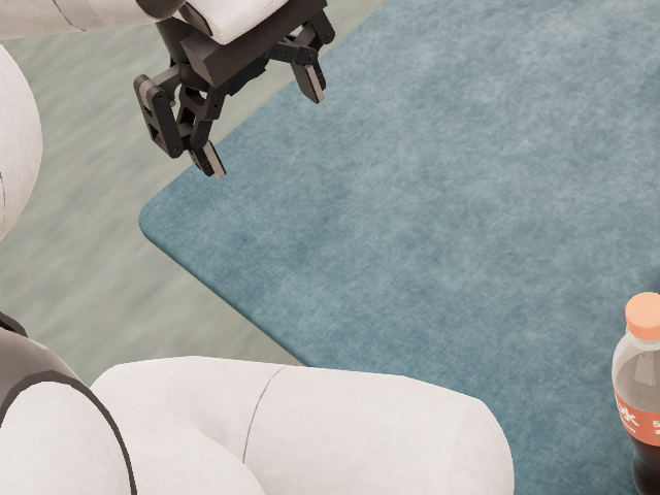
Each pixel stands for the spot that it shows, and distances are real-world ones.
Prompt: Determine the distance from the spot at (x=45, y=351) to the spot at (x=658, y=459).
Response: 65.4 cm

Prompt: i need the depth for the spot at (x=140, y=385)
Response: 76.0 cm

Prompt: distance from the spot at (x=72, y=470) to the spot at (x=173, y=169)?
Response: 211.4 cm

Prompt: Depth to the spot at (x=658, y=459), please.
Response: 101.3 cm

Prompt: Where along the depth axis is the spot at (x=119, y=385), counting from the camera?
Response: 77.3 cm

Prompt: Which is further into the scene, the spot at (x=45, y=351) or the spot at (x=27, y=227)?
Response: The spot at (x=27, y=227)

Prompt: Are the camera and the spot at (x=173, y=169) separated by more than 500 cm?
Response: Nope

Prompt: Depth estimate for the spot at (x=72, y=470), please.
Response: 42.9 cm

